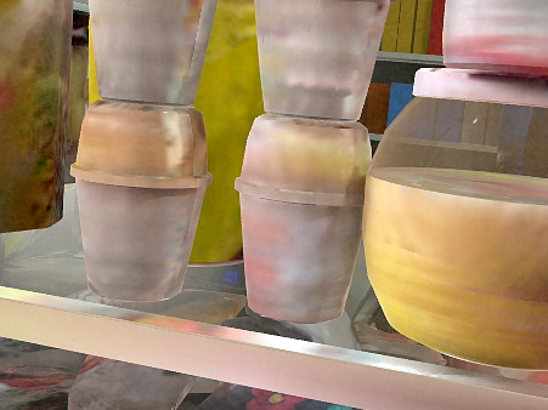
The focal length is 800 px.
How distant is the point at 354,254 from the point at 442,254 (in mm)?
82

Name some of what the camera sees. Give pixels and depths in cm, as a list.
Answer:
- jar (462, 232): 35.3 cm
- snack cup (314, 174): 40.8 cm

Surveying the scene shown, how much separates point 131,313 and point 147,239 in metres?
0.041

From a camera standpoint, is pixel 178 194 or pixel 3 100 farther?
pixel 3 100

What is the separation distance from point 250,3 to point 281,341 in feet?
0.760

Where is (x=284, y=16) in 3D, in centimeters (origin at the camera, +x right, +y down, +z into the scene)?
(0.6, -9.6, 40.2)

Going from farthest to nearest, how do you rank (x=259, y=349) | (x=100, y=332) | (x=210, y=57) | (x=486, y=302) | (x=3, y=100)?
(x=3, y=100) > (x=210, y=57) > (x=100, y=332) > (x=259, y=349) > (x=486, y=302)

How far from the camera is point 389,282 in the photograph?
1.285 ft

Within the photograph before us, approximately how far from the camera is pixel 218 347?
1.294ft

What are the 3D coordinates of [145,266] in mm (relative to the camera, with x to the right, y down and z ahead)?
(-71, 34, 439)

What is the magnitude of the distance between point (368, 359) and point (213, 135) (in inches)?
8.00

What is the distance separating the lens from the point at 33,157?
607 millimetres

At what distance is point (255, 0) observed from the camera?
1.383ft

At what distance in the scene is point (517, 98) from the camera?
357 millimetres

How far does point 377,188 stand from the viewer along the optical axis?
396 millimetres

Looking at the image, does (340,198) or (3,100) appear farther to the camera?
(3,100)

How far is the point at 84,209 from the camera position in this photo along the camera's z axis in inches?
17.38

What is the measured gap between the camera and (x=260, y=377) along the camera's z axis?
0.389 metres
